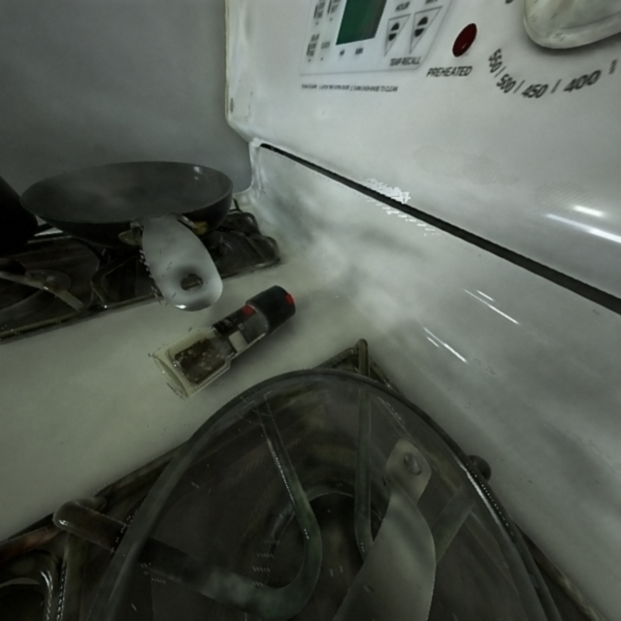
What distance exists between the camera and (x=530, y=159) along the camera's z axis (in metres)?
0.081

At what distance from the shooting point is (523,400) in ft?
0.461

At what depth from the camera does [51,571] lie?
0.091 metres

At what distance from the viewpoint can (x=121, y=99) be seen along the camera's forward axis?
29.9 centimetres

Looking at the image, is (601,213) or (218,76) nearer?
(601,213)

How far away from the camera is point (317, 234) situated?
0.294m

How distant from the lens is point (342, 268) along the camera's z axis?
0.854 feet

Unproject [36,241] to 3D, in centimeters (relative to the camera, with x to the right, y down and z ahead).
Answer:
(-42.0, -10.6, 28.1)

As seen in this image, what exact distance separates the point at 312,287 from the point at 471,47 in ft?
0.672

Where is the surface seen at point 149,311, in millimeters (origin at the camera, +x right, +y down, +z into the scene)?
(-182, 2, 207)

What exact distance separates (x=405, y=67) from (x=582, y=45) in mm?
80

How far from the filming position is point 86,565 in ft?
0.311

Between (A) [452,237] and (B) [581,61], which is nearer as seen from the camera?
(B) [581,61]

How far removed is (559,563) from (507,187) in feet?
0.702

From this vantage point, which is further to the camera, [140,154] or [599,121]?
[140,154]

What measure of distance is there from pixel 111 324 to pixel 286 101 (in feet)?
1.012

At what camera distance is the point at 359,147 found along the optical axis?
0.473ft

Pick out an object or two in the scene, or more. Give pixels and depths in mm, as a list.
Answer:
- grate (33, 281): 172 mm
- spice grinder jar (210, 348): 137 mm
- grey frying pan (103, 211): 250 mm
